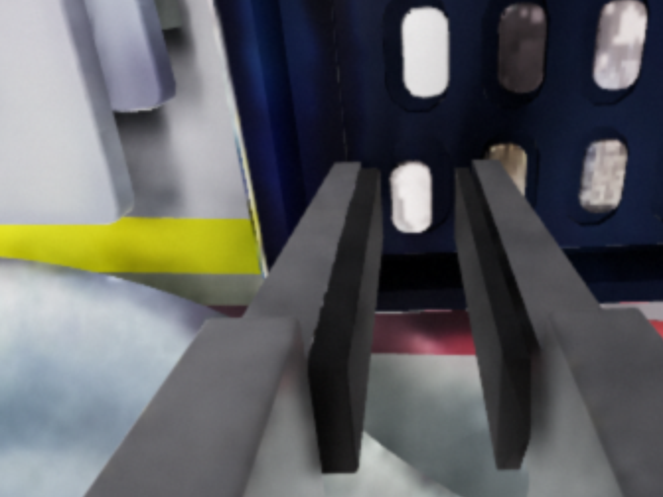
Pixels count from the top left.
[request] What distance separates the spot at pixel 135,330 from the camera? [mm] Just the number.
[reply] 87
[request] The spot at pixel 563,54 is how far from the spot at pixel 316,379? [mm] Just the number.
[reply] 64
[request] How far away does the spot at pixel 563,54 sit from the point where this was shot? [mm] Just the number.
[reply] 72
